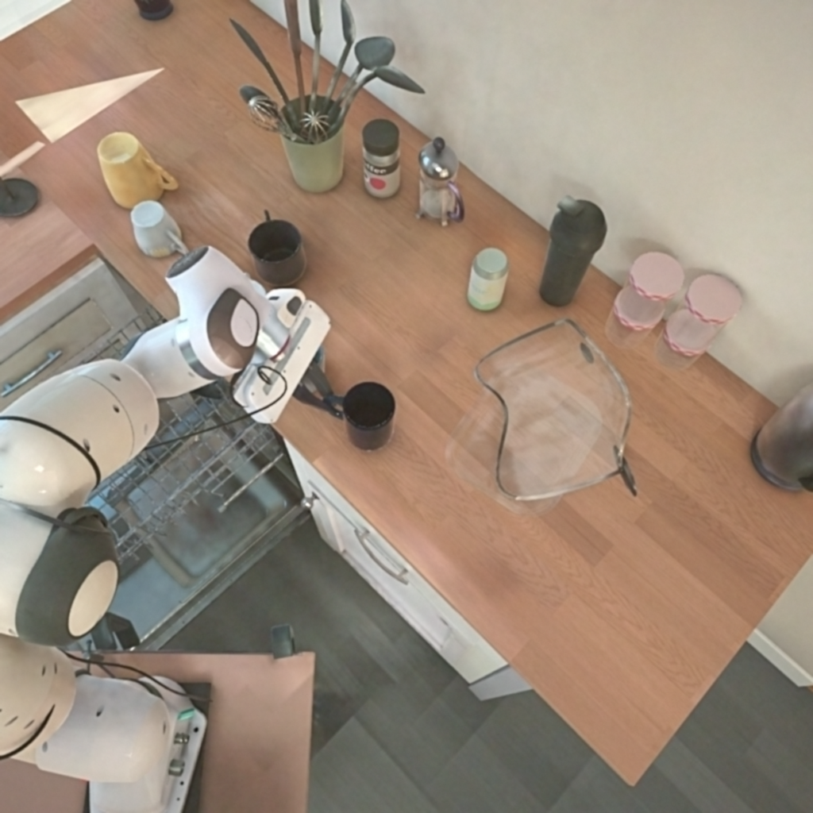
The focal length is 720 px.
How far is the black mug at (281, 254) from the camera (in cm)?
130.3
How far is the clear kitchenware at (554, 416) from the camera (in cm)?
113.8
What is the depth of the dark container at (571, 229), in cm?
120.0
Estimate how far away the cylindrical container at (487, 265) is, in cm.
127.5
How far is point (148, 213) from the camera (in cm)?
133.3
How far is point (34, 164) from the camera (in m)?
1.48
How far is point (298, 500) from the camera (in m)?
1.86
